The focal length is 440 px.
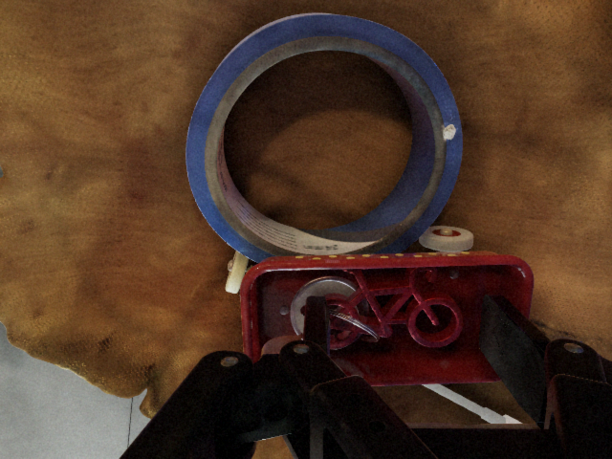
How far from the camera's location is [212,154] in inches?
5.81

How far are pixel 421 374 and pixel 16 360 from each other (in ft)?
0.632

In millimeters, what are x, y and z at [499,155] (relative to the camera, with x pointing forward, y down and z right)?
(170, -28, 74)

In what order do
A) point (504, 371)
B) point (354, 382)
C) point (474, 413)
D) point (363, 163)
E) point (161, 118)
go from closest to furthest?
point (354, 382)
point (504, 371)
point (161, 118)
point (363, 163)
point (474, 413)

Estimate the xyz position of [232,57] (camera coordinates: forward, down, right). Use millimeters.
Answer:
(135, -52, -22)

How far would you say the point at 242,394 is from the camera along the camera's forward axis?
10.9 centimetres

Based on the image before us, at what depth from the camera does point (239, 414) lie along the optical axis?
0.360ft

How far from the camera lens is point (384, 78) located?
17.0 cm

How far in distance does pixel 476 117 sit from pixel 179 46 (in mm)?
111

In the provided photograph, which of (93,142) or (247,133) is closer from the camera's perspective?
(93,142)

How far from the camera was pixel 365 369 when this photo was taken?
16.6 centimetres

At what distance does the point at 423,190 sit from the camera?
0.163 m

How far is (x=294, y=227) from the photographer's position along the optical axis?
19.2 cm

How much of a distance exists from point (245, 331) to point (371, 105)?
0.323 ft

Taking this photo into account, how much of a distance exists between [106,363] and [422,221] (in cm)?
13.1

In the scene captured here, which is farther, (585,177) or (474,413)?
(474,413)

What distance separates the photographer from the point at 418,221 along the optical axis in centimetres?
16.6
